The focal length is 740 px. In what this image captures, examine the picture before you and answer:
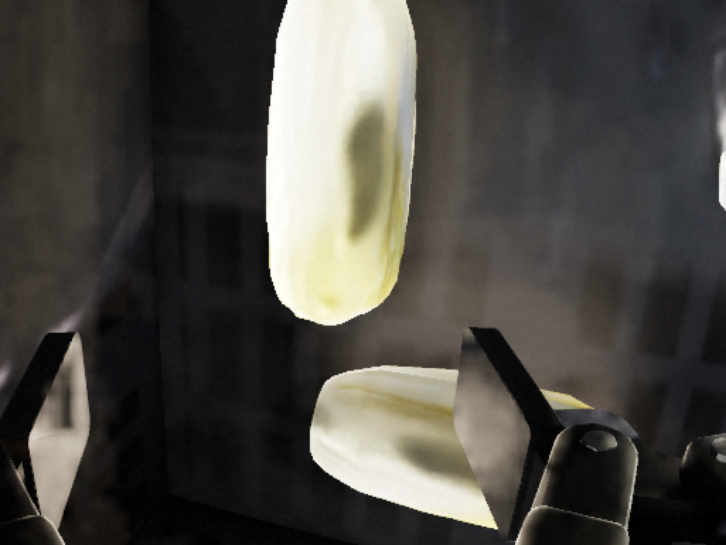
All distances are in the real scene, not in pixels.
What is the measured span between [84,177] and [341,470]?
0.448ft

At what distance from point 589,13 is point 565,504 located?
7.38 inches

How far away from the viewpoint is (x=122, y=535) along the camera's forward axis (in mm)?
297

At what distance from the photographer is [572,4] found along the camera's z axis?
0.225m

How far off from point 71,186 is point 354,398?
122mm

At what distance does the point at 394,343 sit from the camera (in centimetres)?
28.1

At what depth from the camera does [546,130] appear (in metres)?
0.241

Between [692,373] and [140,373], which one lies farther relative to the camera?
[140,373]

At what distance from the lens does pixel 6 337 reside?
207 mm

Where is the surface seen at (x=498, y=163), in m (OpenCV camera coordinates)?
(0.047, -0.037, 0.249)

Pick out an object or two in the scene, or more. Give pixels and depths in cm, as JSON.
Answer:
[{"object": "whitish rounded cylinder", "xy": [334, 58], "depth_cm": 20.8}]

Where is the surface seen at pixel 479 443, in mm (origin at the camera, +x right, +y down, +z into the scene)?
(21, 30, 125)

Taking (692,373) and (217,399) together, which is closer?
(692,373)

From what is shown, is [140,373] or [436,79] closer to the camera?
[436,79]

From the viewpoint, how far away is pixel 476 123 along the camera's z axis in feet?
0.809

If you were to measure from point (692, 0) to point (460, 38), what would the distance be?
80 mm

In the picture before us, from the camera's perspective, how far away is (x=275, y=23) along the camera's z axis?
25.3 centimetres

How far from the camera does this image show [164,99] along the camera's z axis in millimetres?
274
